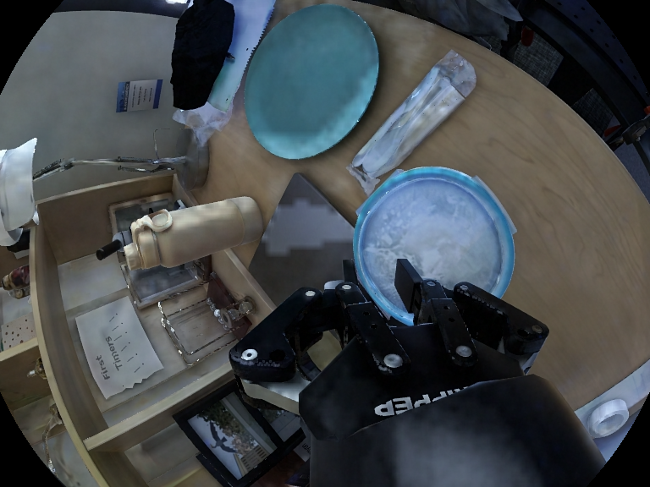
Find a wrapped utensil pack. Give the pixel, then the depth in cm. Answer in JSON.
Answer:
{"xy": [429, 101], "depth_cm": 23.2}

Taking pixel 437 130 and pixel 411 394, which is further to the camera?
pixel 437 130

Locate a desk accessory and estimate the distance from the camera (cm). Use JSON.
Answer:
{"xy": [215, 289], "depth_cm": 61.3}

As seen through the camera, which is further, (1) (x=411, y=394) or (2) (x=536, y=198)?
(2) (x=536, y=198)

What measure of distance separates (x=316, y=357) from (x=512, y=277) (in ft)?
1.084

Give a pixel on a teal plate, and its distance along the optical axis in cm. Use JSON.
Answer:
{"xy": [296, 91], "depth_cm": 33.7}

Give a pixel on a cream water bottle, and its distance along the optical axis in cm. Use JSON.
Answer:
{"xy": [216, 225], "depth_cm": 38.2}

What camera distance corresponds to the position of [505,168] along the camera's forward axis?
210mm

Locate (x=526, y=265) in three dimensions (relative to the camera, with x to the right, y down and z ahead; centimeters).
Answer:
(23.4, 2.5, 21.8)

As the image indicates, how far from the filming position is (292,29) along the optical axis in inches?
11.77

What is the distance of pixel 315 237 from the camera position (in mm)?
373

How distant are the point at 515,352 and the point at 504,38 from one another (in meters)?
0.341

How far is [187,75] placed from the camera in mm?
355

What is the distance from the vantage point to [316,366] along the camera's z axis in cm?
39.4

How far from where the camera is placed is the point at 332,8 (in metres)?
0.245

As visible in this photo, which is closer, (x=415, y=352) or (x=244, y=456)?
(x=415, y=352)

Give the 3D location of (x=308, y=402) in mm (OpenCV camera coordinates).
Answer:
(-5, 47, 62)

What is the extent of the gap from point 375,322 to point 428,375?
28 mm

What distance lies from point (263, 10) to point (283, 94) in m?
0.208

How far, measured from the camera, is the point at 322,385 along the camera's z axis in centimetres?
6.7

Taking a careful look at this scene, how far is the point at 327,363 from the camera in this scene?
15.65 inches
